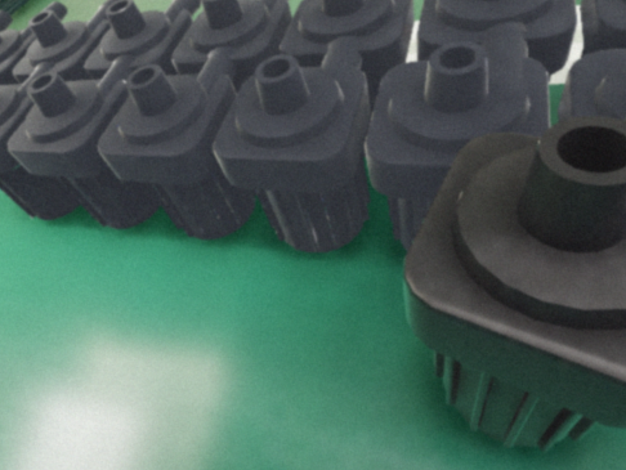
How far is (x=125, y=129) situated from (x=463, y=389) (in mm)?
117

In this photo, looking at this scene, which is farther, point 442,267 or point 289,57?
point 289,57

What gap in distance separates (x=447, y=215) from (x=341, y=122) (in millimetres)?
51

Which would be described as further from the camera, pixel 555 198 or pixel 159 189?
pixel 159 189

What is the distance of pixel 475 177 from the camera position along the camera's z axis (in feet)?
0.262

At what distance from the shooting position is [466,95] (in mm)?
107

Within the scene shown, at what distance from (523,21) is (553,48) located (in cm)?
1.1

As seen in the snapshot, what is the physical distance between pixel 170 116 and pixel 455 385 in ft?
0.347

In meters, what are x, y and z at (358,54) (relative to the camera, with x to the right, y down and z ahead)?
(0.013, -0.055, 0.140)

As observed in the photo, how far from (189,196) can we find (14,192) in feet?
0.296

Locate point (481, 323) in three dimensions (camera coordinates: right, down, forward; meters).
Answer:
(0.024, 0.013, 0.070)

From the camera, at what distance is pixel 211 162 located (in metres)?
0.138

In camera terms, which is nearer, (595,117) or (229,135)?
(595,117)

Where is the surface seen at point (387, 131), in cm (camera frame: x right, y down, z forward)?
(1.8, -2.6, 11.7)

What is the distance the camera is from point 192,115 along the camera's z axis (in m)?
0.134

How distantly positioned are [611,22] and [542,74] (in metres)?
0.024

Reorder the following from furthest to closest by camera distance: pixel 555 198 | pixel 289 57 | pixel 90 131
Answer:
pixel 90 131 → pixel 289 57 → pixel 555 198

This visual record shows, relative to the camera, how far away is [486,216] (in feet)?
0.245

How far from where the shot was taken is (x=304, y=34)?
14.9 centimetres

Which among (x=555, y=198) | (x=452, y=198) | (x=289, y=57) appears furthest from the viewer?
(x=289, y=57)

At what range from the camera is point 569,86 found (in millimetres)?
115

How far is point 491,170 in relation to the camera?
0.080m

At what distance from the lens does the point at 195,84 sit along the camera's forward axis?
142mm
